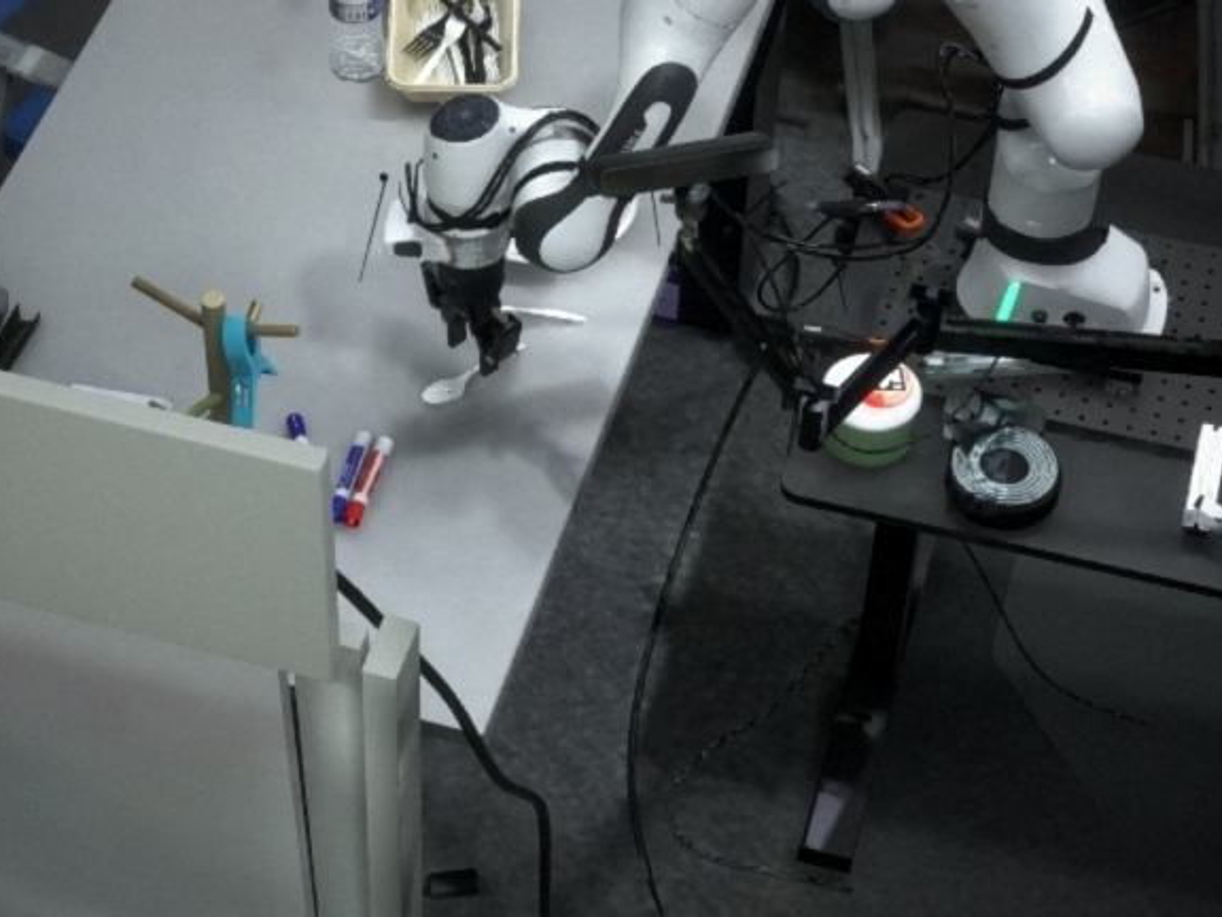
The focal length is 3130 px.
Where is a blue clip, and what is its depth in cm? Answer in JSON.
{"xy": [238, 351], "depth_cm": 301.0}
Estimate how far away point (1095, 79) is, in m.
3.04
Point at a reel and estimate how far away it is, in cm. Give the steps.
Position in the image: (987, 480)
Endpoints: (944, 475), (1062, 483)
Size in pixels = sqrt((1062 - 944)**2 + (483 - 475)**2) = 118 px
Actual size ~ 12.1 cm
Distance from the camera = focal length * actual size / size in pixels = 3130 * 12.1 / 118 = 321.0 cm
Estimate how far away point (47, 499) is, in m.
2.02
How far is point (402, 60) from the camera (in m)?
3.69
